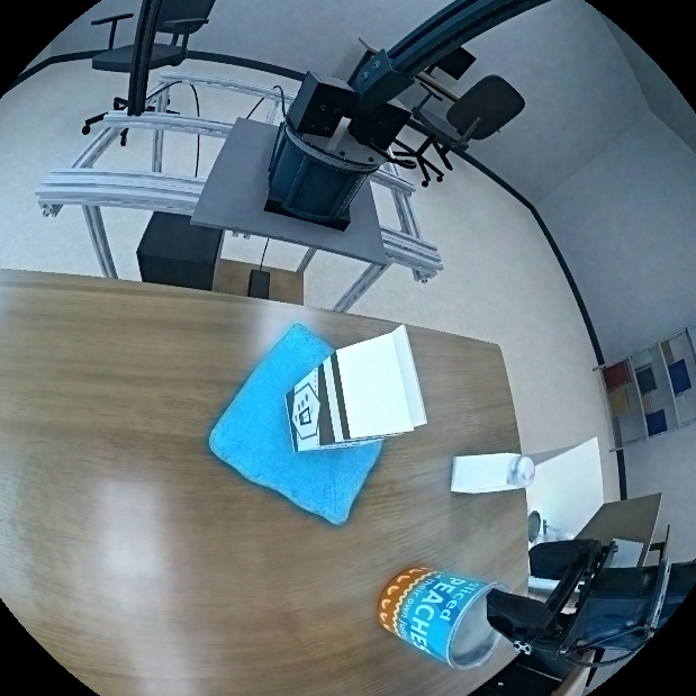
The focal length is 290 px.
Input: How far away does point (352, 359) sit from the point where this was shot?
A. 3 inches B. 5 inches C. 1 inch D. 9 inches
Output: B. 5 inches
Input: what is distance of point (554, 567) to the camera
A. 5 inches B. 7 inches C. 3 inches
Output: A. 5 inches
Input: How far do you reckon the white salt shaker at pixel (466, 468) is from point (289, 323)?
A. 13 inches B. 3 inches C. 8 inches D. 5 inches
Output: C. 8 inches
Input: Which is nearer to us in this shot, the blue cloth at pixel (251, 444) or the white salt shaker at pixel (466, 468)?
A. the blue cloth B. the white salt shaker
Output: A. the blue cloth
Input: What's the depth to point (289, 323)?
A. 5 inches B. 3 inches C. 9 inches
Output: C. 9 inches
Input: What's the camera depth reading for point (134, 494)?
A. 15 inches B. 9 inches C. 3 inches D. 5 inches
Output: D. 5 inches
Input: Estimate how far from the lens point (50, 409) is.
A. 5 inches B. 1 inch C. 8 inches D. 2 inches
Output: A. 5 inches
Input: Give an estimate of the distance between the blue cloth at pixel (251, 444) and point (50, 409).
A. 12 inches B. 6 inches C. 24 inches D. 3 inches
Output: B. 6 inches
